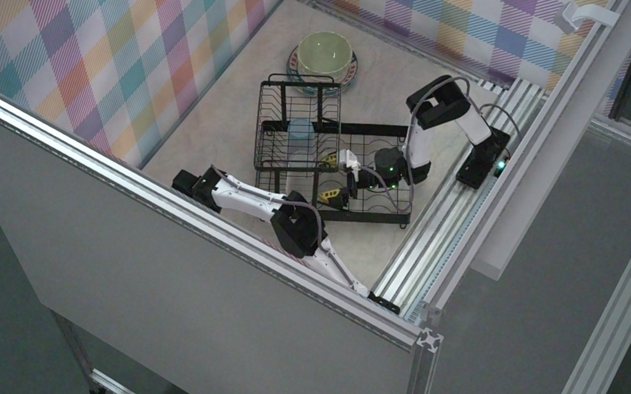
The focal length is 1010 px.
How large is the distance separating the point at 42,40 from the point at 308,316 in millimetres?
879

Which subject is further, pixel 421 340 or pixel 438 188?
pixel 438 188

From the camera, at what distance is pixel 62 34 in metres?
2.163

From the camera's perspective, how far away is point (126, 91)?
8.262 ft

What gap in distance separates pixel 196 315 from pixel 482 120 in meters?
0.953

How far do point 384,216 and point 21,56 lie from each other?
3.247 feet

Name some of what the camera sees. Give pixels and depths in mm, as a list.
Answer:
- light green bowl (325, 50): 2915 mm
- black dish rack (353, 217): 2599 mm

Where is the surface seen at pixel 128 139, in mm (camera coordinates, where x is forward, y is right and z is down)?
(2643, -487, -150)

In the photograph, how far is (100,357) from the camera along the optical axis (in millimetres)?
3260

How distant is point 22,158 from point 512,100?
4.889 ft

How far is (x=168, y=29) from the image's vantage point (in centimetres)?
256.1

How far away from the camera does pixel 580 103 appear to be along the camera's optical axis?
165.5 centimetres

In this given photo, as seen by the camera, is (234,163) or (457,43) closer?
(234,163)

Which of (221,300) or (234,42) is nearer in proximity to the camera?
(221,300)

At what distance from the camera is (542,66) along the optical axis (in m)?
2.820

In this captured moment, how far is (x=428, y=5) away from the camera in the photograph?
2889 mm

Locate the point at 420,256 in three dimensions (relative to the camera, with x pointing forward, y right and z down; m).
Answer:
(2.605, 0.271, 0.154)

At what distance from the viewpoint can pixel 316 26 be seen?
300.1 centimetres
